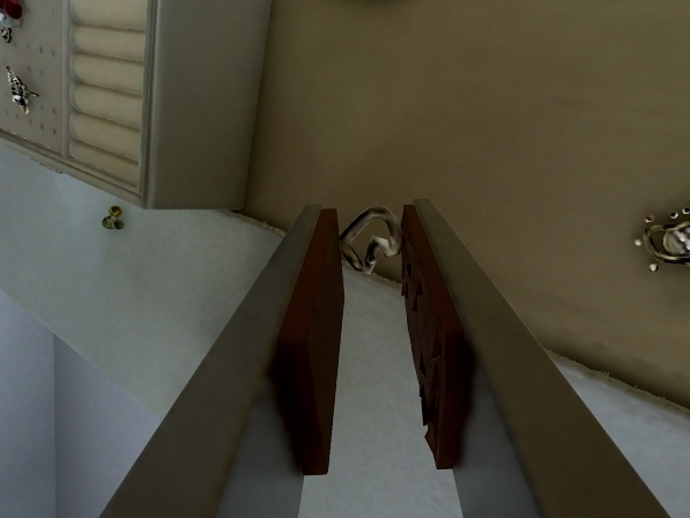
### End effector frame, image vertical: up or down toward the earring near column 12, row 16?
up

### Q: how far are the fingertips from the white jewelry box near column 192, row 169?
roughly 5.7 in

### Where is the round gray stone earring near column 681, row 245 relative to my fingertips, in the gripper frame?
right 4.1 in, down 0.6 in, forward 1.6 in

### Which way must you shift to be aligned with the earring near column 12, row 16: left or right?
left

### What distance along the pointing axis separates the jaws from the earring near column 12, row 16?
roughly 6.6 in

